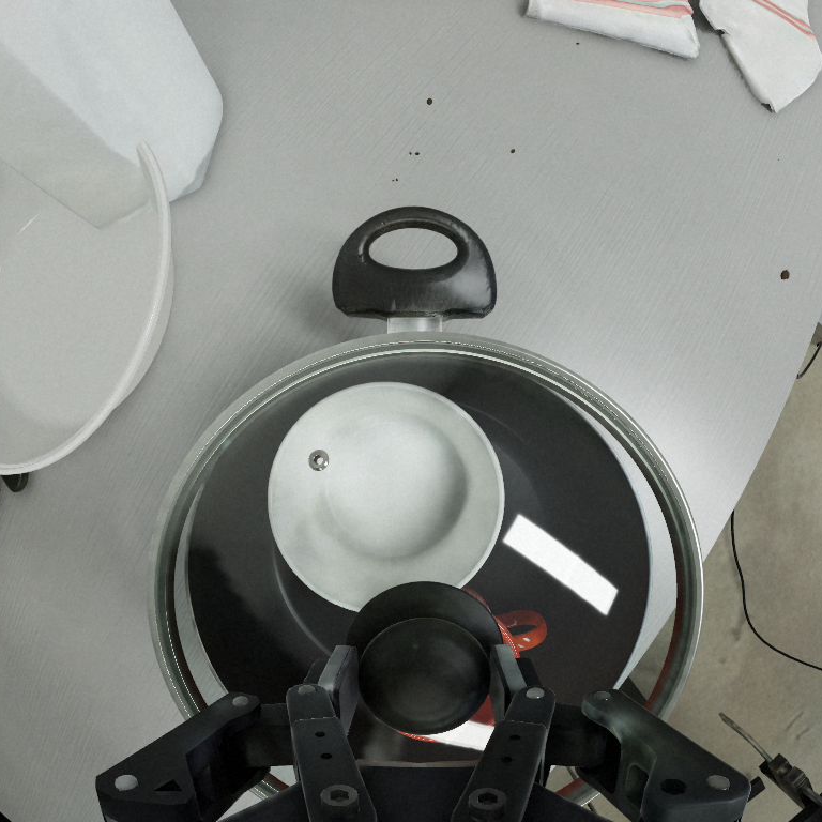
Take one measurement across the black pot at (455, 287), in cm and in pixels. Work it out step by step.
Physical span ≈ 7.9 cm
Edge pixels: (333, 272), (493, 265)
Span in the image = √((493 - 333)² + (272 - 265)²) = 160 px
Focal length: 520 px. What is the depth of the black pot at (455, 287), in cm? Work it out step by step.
Depth = focal length · physical span / span in the image = 520 · 7.9 / 160 = 25.7 cm
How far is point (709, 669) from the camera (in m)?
1.289
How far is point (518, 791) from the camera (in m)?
0.079
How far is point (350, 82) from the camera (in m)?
0.358
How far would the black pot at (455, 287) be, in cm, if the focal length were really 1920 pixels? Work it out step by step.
Depth = focal length · physical span / span in the image = 1920 · 7.9 / 160 = 94.8 cm
